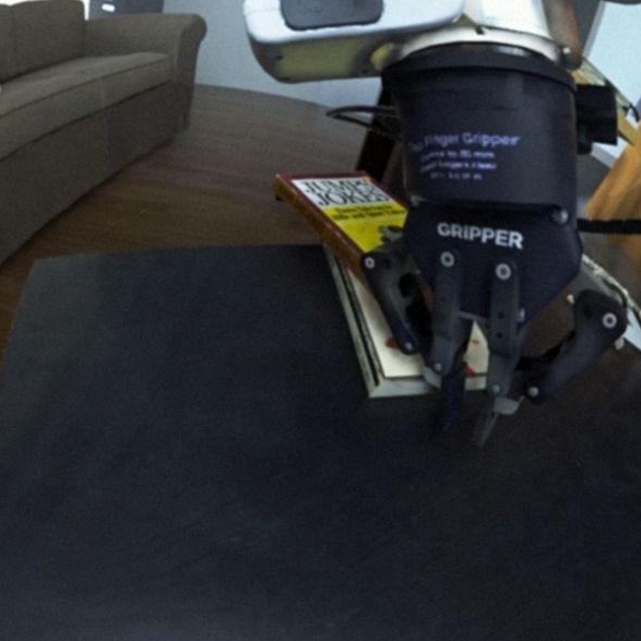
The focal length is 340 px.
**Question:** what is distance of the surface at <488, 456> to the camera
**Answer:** From the lens, the surface at <488, 456> is about 7.2 in away.

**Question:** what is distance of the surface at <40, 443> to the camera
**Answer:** From the lens, the surface at <40, 443> is about 4.6 in away.

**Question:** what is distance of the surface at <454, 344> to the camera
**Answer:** From the lens, the surface at <454, 344> is about 6.2 in away.

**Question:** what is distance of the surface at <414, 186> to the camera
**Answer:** From the lens, the surface at <414, 186> is about 4.7 in away.

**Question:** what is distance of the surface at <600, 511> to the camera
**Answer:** From the lens, the surface at <600, 511> is about 6.6 in away.

